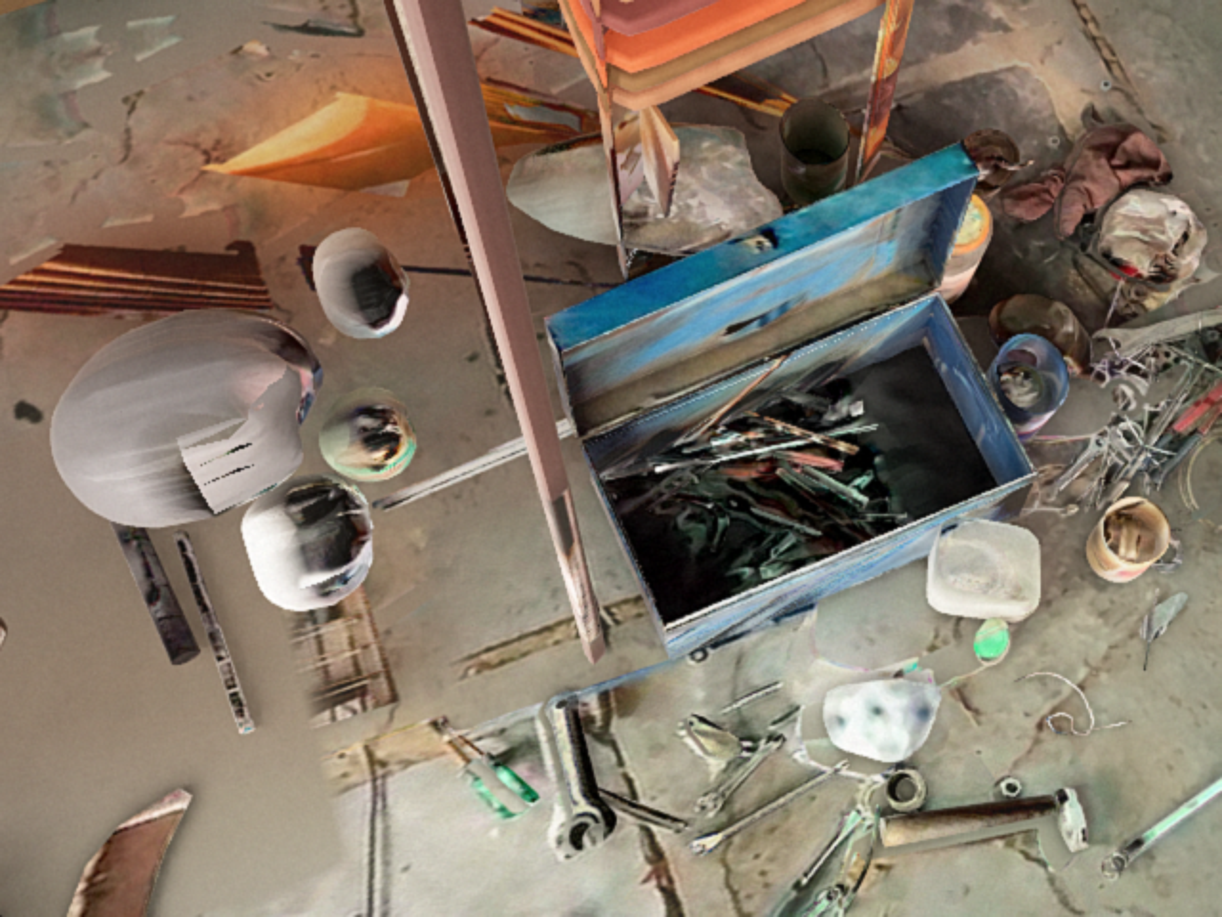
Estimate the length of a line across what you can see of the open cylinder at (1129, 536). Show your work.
Real size ≈ 12.0 cm
Edge pixels: (1095, 571), (1158, 508)
Apparent size = √((1158 − 1095)² + (571 − 508)²) = 89 px
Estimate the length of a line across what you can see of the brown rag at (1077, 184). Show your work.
Real size ≈ 23.5 cm
Edge pixels: (1016, 217), (1154, 144)
Apparent size = √((1154 − 1016)² + (217 − 144)²) = 156 px
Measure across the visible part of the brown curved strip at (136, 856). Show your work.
Real size ≈ 8.2 cm
Edge pixels: (103, 844), (160, 866)
Apparent size = √((160 − 103)² + (866 − 844)²) = 61 px
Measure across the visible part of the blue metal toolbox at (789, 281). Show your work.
Real size ≈ 55.1 cm
Edge pixels: (557, 380), (967, 206)
Apparent size = √((967 − 557)² + (380 − 206)²) = 445 px
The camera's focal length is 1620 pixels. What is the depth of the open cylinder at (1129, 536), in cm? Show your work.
Depth = focal length × real size ÷ apparent size = 1620 × 12.0 ÷ 89 = 218.4 cm
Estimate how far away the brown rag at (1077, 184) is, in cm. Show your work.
Depth = focal length × real size ÷ apparent size = 1620 × 23.5 ÷ 156 = 244.0 cm
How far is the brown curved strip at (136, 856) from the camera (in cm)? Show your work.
Depth = focal length × real size ÷ apparent size = 1620 × 8.2 ÷ 61 = 217.8 cm
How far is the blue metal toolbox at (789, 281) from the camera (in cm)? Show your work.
Depth = focal length × real size ÷ apparent size = 1620 × 55.1 ÷ 445 = 200.6 cm
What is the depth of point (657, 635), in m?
2.216
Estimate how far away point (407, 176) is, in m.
2.461
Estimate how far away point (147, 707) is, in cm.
222.5
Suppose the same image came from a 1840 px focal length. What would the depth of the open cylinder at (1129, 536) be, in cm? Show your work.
Depth = focal length × real size ÷ apparent size = 1840 × 12.0 ÷ 89 = 248.1 cm
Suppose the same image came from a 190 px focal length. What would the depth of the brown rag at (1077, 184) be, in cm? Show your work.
Depth = focal length × real size ÷ apparent size = 190 × 23.5 ÷ 156 = 28.6 cm
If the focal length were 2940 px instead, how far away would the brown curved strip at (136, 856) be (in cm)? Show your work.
Depth = focal length × real size ÷ apparent size = 2940 × 8.2 ÷ 61 = 395.2 cm
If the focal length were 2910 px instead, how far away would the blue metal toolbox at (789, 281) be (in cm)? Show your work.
Depth = focal length × real size ÷ apparent size = 2910 × 55.1 ÷ 445 = 360.3 cm
